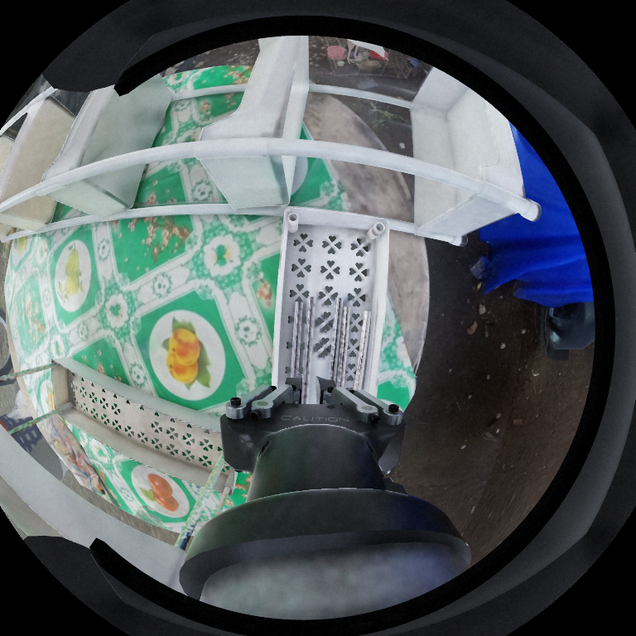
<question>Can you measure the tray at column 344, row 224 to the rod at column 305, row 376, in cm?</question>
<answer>15.8 cm</answer>
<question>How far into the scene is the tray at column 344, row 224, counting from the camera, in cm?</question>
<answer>24.2 cm</answer>
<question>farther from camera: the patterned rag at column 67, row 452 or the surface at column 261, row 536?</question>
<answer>the patterned rag at column 67, row 452</answer>
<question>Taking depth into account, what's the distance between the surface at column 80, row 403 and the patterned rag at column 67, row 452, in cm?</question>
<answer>14.2 cm</answer>
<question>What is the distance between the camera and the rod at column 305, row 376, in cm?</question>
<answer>25.2 cm</answer>
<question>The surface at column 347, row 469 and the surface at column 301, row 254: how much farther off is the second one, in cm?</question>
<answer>19.1 cm</answer>
